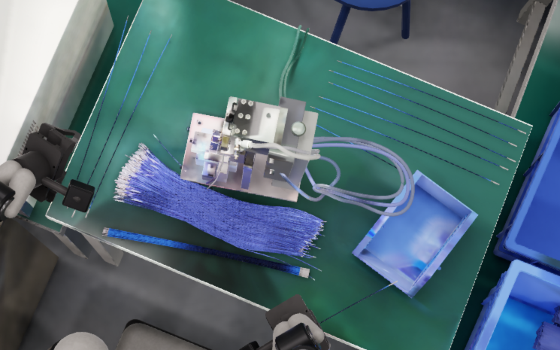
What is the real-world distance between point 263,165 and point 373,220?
0.728ft

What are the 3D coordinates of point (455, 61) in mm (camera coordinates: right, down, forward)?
(460, -297, 2959)

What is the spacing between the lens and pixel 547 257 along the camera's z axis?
2.081 metres

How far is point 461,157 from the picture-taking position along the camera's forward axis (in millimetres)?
2059

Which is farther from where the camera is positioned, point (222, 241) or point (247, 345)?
point (222, 241)

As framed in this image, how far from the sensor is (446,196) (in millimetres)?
1982

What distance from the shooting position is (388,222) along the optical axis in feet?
6.647

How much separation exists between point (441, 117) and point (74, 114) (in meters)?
0.758

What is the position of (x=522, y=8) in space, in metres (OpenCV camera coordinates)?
(0.637, -0.436, 2.966)

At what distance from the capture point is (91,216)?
6.561 ft

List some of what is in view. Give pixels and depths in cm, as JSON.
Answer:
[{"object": "grey press machine", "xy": [270, 124], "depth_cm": 173.0}, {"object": "blue wires", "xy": [212, 198], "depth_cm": 199.8}, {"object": "blue plastic bin", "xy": [424, 235], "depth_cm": 202.5}]

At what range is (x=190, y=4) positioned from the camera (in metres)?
2.083

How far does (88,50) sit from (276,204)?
503mm

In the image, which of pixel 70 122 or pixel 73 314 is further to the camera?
pixel 73 314

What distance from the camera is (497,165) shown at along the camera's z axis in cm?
205.8

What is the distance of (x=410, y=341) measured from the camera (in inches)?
78.42

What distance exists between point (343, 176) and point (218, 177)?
0.231 m

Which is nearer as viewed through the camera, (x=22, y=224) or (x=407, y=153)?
(x=407, y=153)
